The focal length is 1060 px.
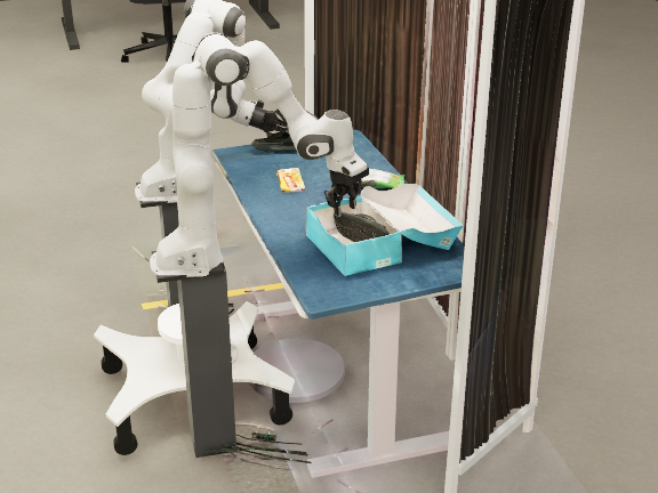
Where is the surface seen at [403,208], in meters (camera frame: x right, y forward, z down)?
(0.250, 3.540, -0.128)

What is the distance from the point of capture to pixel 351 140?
3.173 metres

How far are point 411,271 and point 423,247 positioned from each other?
15.3cm

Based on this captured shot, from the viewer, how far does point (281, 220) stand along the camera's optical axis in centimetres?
350.3

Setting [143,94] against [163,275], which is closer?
[163,275]

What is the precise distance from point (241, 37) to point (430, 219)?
36.72 inches

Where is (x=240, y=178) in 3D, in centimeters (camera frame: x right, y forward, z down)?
(-31.7, 377.8, -24.3)

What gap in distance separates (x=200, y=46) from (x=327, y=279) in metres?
0.783

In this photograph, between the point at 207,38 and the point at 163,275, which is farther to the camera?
the point at 163,275

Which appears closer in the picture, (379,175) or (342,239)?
(342,239)

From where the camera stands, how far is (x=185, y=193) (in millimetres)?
3054

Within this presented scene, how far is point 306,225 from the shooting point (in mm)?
3390

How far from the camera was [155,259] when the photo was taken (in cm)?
325.1

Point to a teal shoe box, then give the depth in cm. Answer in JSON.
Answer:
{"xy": [441, 227], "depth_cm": 338.8}

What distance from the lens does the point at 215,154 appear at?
3.955m

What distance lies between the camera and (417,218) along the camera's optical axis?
11.455 feet

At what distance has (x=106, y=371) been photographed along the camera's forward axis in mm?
3945

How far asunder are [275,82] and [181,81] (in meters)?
0.268
